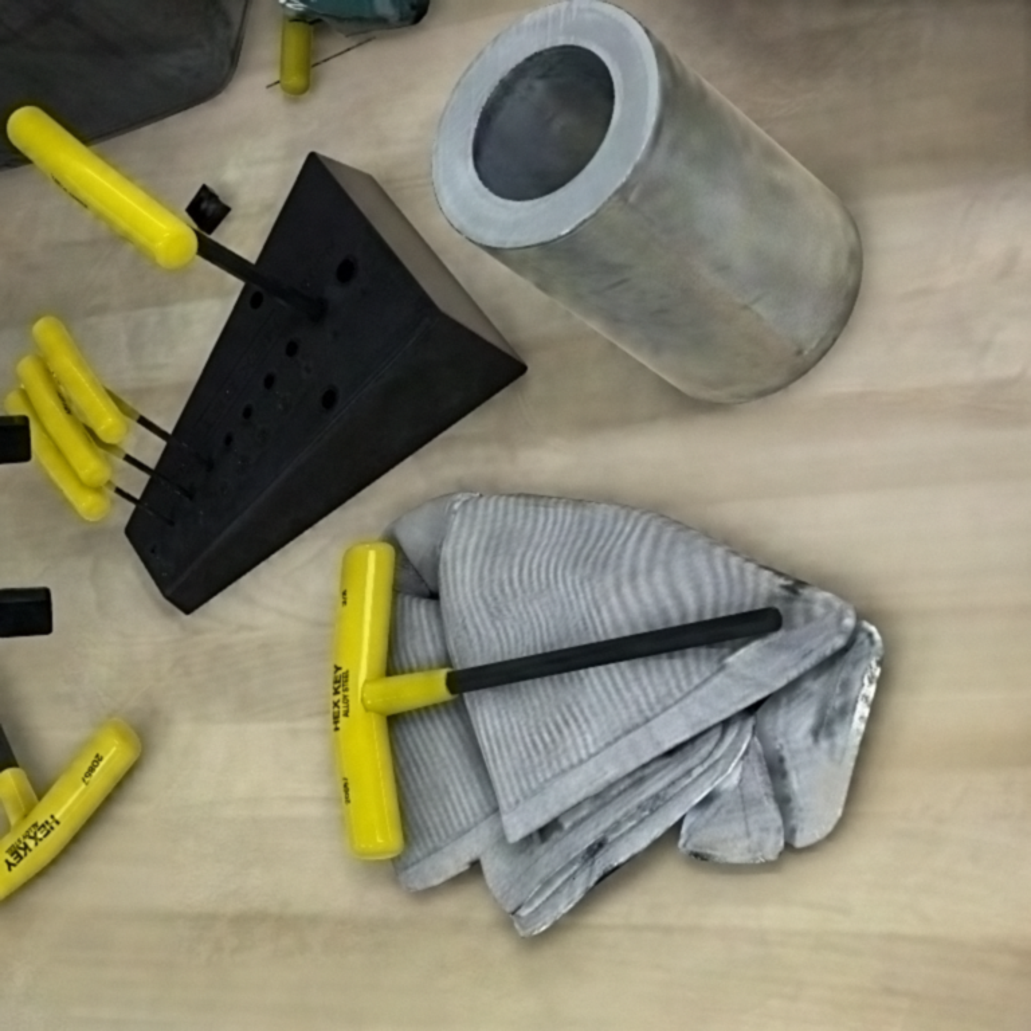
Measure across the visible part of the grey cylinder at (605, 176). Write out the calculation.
True size ≈ 18.1 cm
Endpoints: (472, 59), (817, 363)
Size in pixels = √((817 − 472)² + (363 − 59)²) = 460 px
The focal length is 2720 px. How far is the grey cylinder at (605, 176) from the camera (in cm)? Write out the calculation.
Depth = focal length × true size ÷ size in pixels = 2720 × 18.1 ÷ 460 = 107.0 cm
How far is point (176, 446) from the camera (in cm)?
119.8
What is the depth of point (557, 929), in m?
1.054
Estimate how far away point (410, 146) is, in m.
1.251
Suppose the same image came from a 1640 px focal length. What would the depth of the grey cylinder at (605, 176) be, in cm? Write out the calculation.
Depth = focal length × true size ÷ size in pixels = 1640 × 18.1 ÷ 460 = 64.5 cm
